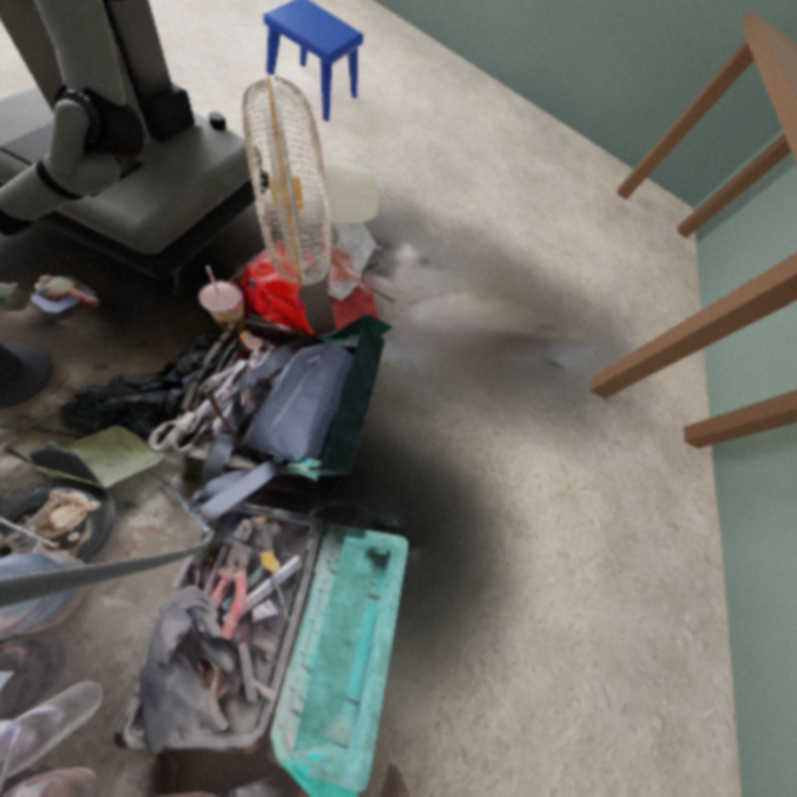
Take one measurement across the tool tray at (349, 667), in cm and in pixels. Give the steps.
Physical size ≈ 17.9 cm
Edges: (291, 654), (386, 670)
Apparent size = √((386 - 291)² + (670 - 654)²) = 96 px
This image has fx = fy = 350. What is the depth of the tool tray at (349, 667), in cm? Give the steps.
Distance from the camera = focal length · physical size / apparent size = 350 · 17.9 / 96 = 65.3 cm
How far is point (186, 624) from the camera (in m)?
0.590
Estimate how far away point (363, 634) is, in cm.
74.5
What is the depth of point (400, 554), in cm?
76.4
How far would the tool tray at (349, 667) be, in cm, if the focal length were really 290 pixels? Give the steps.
Distance from the camera = focal length · physical size / apparent size = 290 · 17.9 / 96 = 54.1 cm
